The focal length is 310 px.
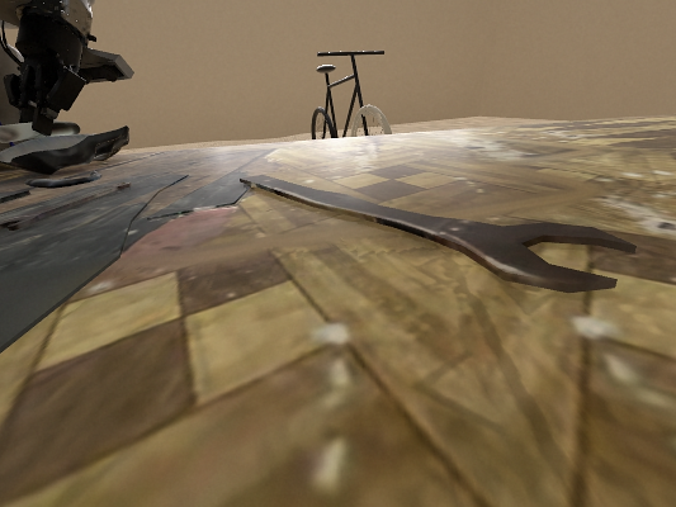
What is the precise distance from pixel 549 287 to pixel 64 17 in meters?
0.75

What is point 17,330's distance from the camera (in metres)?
0.12

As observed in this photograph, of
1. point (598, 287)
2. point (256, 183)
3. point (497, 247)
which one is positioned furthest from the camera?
point (256, 183)

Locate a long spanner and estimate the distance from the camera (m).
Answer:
(466,238), 0.145 m

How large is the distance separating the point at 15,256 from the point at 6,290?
0.173 ft

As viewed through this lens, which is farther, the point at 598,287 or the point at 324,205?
the point at 324,205

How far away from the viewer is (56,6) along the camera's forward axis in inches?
19.61

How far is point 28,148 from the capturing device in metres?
0.56

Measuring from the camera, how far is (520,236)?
14.2 cm

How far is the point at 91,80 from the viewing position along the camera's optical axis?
618 mm

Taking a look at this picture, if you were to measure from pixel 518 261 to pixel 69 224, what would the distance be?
11.44 inches

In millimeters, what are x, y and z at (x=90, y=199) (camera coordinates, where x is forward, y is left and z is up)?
(293, 226, 50)

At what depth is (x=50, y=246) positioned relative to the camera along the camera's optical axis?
0.20m

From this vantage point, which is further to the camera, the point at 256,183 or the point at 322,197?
the point at 256,183

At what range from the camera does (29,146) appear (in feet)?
1.83

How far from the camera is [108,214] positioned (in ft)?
0.81

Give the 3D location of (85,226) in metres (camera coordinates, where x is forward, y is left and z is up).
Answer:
(0.226, 0.178, 0.020)

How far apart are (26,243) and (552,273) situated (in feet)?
0.96

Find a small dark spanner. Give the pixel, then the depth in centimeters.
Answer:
[9,224], 23.6 centimeters
